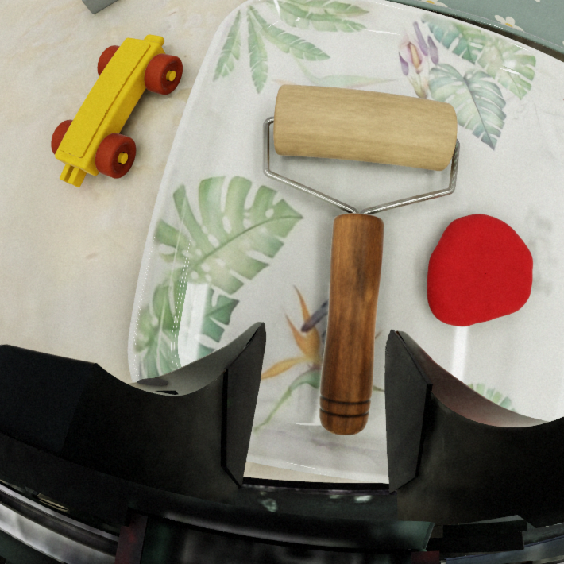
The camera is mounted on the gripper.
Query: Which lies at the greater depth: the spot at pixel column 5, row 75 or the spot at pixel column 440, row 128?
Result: The spot at pixel column 5, row 75
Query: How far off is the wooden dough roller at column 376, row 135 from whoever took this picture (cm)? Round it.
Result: 18 cm
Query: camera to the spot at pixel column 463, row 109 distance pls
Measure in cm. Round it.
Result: 21 cm
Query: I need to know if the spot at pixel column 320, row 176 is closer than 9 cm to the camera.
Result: No
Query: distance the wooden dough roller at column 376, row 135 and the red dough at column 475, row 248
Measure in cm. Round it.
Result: 8 cm
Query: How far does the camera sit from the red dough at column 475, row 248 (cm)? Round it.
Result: 18 cm
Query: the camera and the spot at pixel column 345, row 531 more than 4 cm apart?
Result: No
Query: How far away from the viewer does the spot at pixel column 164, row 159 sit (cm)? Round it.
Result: 23 cm
